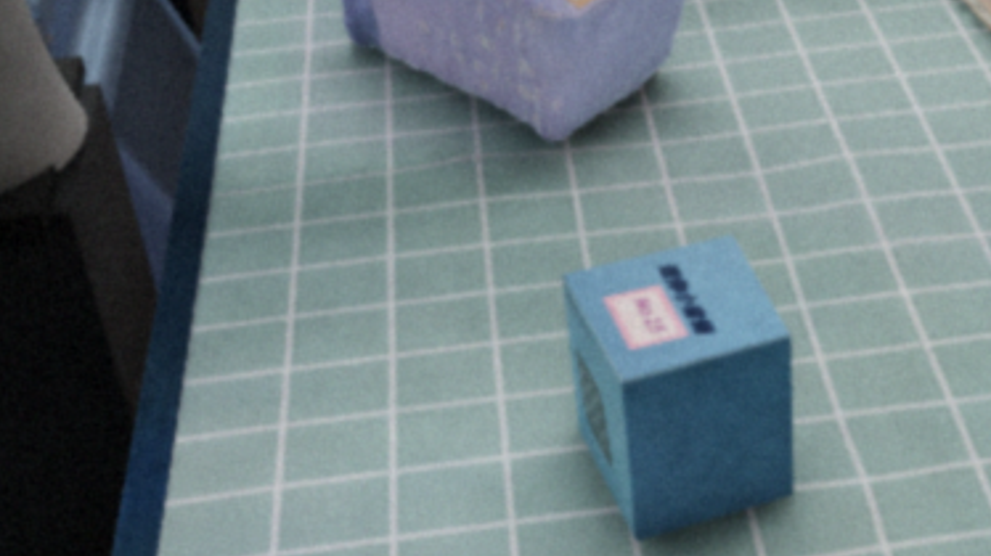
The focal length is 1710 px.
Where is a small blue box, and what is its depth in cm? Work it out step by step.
Position in the image: (687, 385)
Edge pixels: (654, 253), (716, 515)
Size in pixels = √((716 − 654)² + (515 − 253)²) = 269 px
Actual size ≈ 10.8 cm
Distance = focal length × actual size / size in pixels = 1710 × 10.8 / 269 = 68.7 cm
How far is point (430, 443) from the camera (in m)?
0.737
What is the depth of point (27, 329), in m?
0.951
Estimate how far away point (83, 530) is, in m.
1.040
